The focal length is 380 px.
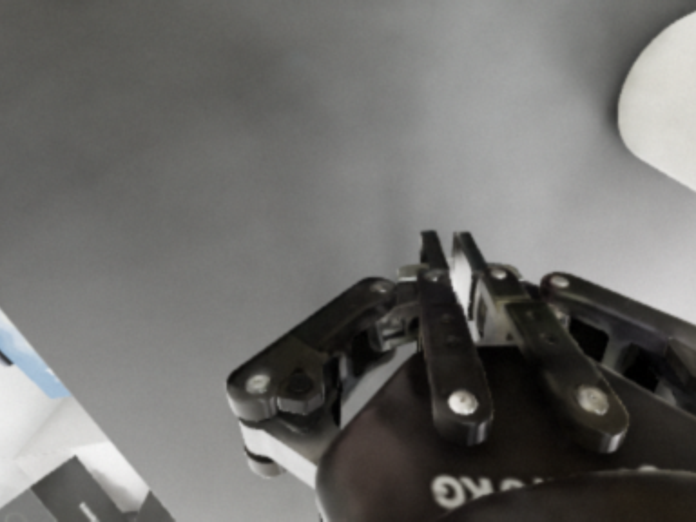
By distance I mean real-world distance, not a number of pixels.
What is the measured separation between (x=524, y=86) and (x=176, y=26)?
15.4 centimetres

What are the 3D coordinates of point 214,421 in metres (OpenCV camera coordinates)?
(-0.095, 0.117, 0.293)

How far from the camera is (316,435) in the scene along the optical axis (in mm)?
85

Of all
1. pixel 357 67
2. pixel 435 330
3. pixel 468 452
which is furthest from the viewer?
pixel 357 67

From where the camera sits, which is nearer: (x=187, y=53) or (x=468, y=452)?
(x=468, y=452)

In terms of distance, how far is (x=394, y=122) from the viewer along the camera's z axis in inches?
7.18

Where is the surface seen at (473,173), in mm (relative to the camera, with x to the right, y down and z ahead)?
(66, -45, 192)

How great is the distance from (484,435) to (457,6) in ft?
0.547

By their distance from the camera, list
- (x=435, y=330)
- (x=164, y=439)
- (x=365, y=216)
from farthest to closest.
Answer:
(x=164, y=439) → (x=365, y=216) → (x=435, y=330)

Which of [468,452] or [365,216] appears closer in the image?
[468,452]

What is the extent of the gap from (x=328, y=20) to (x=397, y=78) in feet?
0.121

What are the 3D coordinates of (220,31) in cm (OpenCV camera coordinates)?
(-5.3, -9.7, 16.9)

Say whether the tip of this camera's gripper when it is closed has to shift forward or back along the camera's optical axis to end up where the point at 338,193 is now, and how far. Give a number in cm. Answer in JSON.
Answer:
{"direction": "forward", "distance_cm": 3.3}

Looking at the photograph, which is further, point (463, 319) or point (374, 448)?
point (463, 319)

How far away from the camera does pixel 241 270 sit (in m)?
0.228

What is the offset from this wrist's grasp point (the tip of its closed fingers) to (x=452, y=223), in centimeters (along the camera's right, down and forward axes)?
(1.5, -1.7, 3.8)

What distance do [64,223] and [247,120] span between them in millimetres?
115

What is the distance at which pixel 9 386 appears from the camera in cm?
67.4

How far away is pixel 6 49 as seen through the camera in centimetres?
17.9

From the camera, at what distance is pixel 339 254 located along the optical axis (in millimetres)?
220

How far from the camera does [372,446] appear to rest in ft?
0.242

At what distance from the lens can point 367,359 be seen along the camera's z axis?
12.2cm

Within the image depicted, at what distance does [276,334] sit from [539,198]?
0.577 ft

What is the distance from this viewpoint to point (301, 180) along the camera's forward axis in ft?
0.654

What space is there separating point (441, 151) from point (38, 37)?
0.586 feet

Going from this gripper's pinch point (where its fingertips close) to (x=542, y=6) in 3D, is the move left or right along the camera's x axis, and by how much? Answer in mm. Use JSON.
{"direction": "right", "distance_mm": 41}

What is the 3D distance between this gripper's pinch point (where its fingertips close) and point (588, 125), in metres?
0.099
